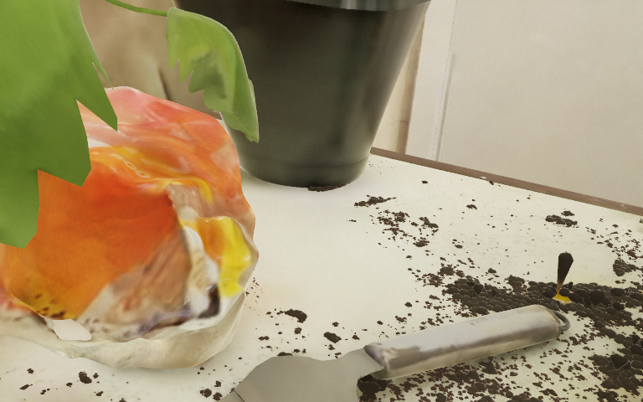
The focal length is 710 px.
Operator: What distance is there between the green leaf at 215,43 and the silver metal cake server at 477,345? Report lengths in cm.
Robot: 19.4 cm
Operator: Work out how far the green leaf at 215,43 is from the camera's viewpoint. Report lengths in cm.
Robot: 17.2 cm
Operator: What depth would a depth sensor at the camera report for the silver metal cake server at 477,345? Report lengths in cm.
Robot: 30.8 cm
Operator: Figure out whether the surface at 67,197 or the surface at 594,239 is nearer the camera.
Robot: The surface at 67,197
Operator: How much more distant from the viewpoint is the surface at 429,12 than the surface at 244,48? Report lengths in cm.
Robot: 72.0 cm
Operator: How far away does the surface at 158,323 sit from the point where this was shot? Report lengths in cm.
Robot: 30.7 cm
